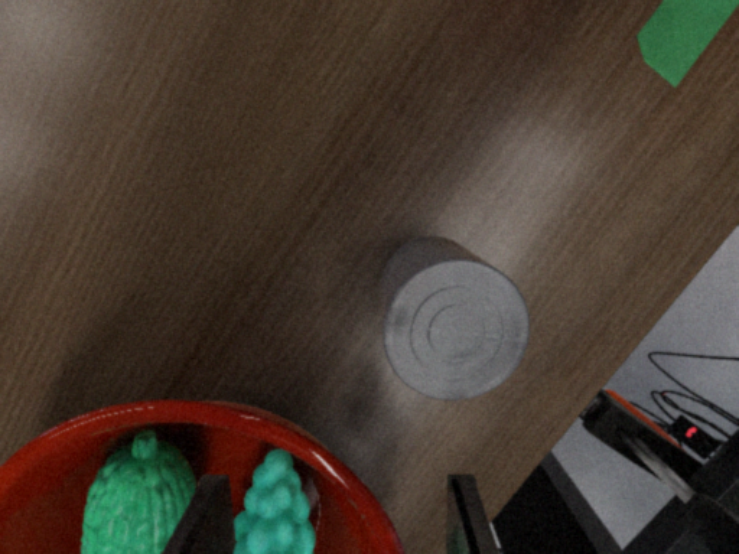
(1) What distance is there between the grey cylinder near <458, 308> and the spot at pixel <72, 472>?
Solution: 165 millimeters
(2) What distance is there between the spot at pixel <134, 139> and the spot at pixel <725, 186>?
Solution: 239 millimeters
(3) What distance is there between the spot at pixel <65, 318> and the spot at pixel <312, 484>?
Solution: 131 millimeters
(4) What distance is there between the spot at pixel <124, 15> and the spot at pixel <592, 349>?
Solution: 233 millimeters
